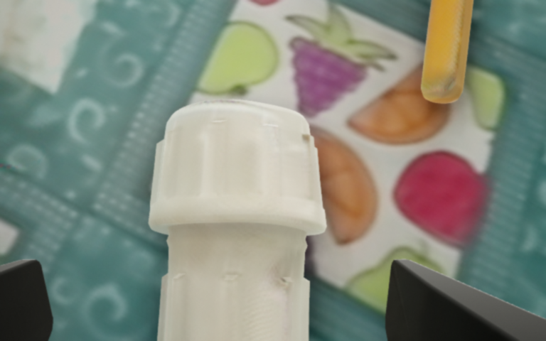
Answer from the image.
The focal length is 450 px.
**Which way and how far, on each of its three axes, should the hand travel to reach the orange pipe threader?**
Right 5.8 centimeters / up 3.5 centimeters / forward 5.8 centimeters

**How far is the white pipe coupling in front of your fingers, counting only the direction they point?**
2.2 centimeters

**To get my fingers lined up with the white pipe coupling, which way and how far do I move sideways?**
Right 0.4 centimeters

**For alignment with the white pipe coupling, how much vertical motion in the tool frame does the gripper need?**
Up 1.6 centimeters

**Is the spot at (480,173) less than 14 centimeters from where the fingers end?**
Yes

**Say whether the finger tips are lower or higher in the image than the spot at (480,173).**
Lower

